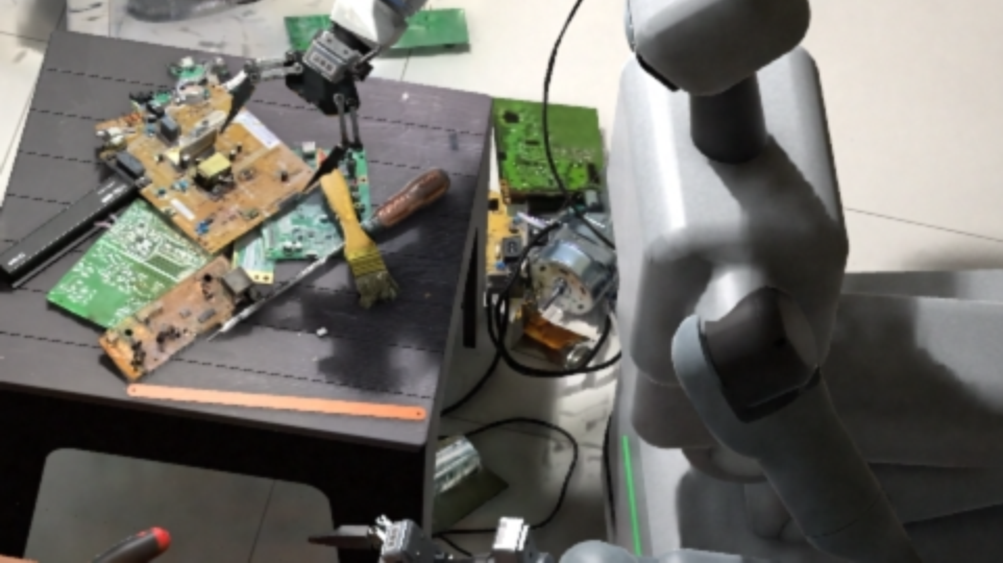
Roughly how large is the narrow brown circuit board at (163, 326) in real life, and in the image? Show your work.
True size ≈ 17.2 cm
Edges: (112, 361), (245, 273)
Size in the image = √((245 - 112)² + (361 - 273)²) = 159 px
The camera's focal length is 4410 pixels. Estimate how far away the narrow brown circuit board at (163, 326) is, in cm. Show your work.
Depth = focal length · true size / size in the image = 4410 · 17.2 / 159 = 477.1 cm
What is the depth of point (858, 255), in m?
5.211
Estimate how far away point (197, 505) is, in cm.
488.5
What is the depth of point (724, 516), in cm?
461.1
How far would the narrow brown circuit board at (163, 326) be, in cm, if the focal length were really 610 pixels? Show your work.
Depth = focal length · true size / size in the image = 610 · 17.2 / 159 = 66.0 cm
